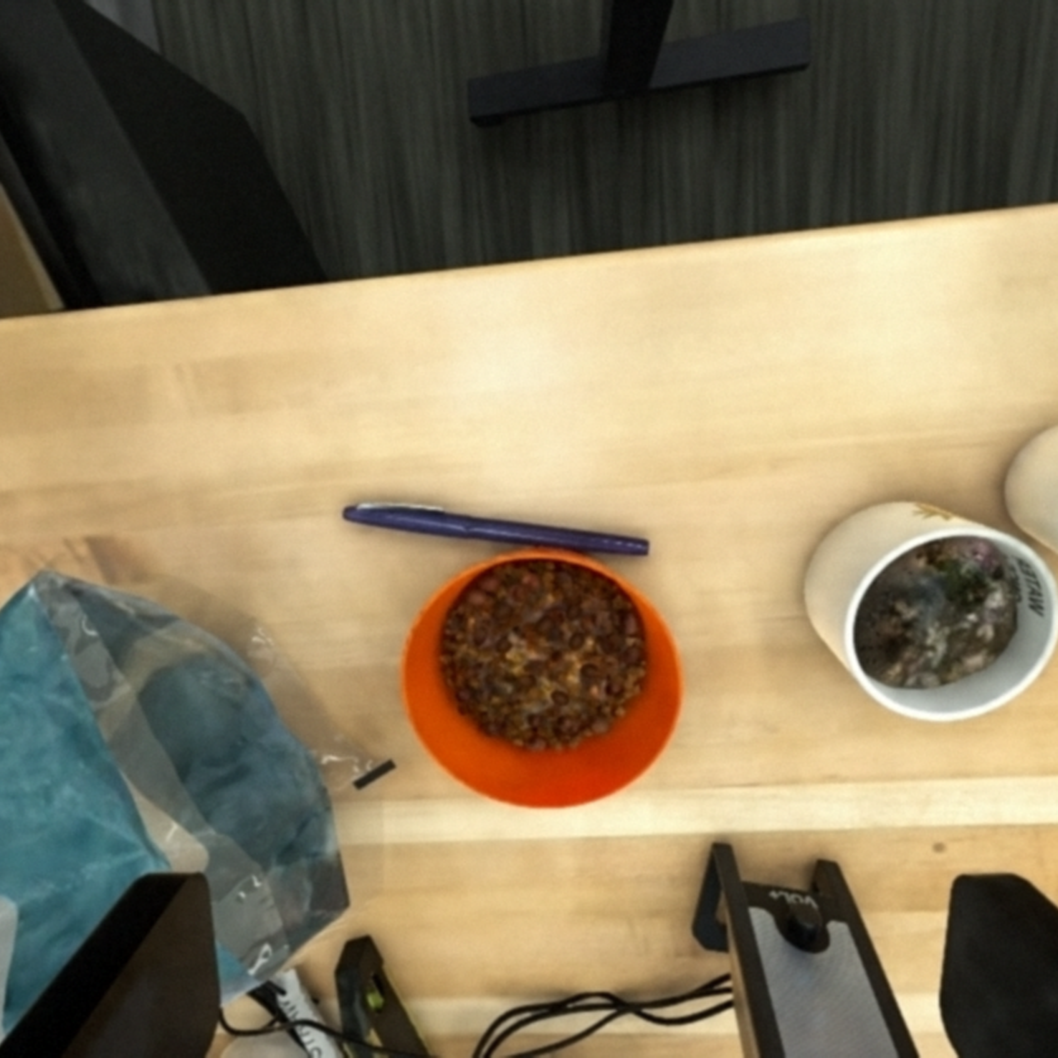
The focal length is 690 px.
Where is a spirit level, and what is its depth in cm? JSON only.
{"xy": [372, 991], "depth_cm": 37.9}
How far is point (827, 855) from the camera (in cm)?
36.1
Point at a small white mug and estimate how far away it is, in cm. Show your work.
Pixel: (885, 529)
Endpoints: (893, 710), (964, 519)
Span in pixels = √((964 − 893)² + (710 − 519)²) = 204 px
True span ≈ 8.0 cm
Distance from the camera = focal length × true span ÷ span in pixels = 690 × 8.0 ÷ 204 = 27.1 cm
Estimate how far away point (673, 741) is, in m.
0.352
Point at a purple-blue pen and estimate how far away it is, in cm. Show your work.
Pixel: (531, 536)
Endpoints: (344, 510), (649, 548)
Span in pixels = √((649 − 344)² + (548 − 510)²) = 307 px
True span ≈ 14.2 cm
Distance from the camera = focal length × true span ÷ span in pixels = 690 × 14.2 ÷ 307 = 31.9 cm
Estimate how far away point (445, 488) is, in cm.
32.8
